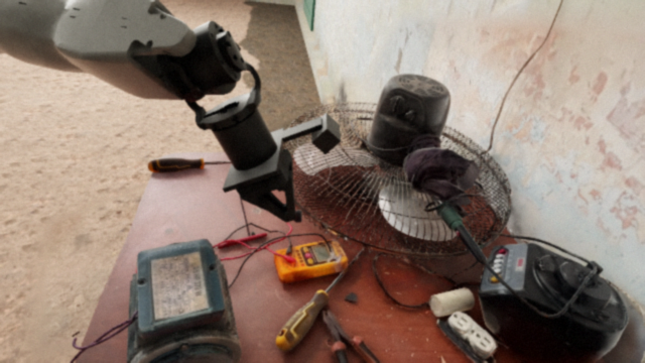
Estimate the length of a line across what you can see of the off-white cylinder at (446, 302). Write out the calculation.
Actual size ≈ 6.3 cm
Edge pixels: (430, 307), (473, 296)
Size in pixels = √((473 − 430)² + (307 − 296)²) = 44 px
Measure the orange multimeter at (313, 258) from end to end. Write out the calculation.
Actual size ≈ 11.0 cm
Edge pixels: (275, 266), (344, 252)
Size in pixels = √((344 − 275)² + (266 − 252)²) = 70 px
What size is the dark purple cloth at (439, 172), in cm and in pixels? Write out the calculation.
Actual size ≈ 11.4 cm
Edge pixels: (405, 159), (472, 186)
Size in pixels = √((472 − 405)² + (186 − 159)²) = 72 px
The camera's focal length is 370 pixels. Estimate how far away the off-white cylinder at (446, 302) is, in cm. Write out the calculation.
Depth = focal length × actual size ÷ size in pixels = 370 × 6.3 ÷ 44 = 53.0 cm
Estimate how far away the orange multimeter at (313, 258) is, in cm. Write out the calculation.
Depth = focal length × actual size ÷ size in pixels = 370 × 11.0 ÷ 70 = 58.1 cm
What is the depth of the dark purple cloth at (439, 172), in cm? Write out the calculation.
Depth = focal length × actual size ÷ size in pixels = 370 × 11.4 ÷ 72 = 58.6 cm
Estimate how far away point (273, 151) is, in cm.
42.4
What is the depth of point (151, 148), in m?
1.969
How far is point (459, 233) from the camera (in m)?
0.506
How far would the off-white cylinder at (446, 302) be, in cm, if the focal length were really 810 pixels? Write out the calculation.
Depth = focal length × actual size ÷ size in pixels = 810 × 6.3 ÷ 44 = 116.0 cm
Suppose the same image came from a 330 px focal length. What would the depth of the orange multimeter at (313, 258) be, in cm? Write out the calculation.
Depth = focal length × actual size ÷ size in pixels = 330 × 11.0 ÷ 70 = 51.9 cm
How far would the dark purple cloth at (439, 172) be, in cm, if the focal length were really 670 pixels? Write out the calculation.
Depth = focal length × actual size ÷ size in pixels = 670 × 11.4 ÷ 72 = 106.1 cm
